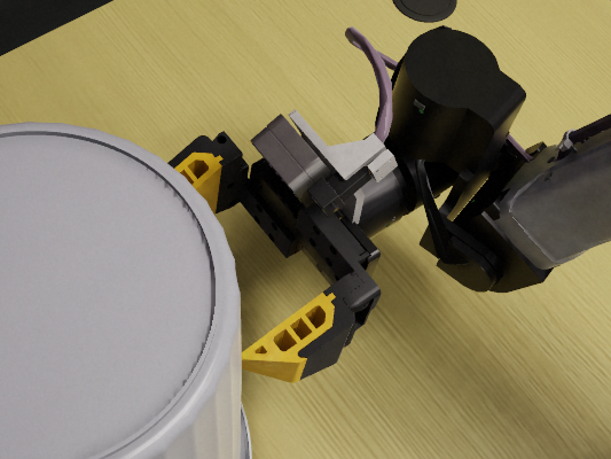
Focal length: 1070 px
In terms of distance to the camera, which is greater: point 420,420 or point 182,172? point 420,420
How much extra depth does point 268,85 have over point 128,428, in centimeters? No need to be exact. 43 cm
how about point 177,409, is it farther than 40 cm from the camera yes
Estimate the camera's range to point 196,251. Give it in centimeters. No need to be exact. 52 cm
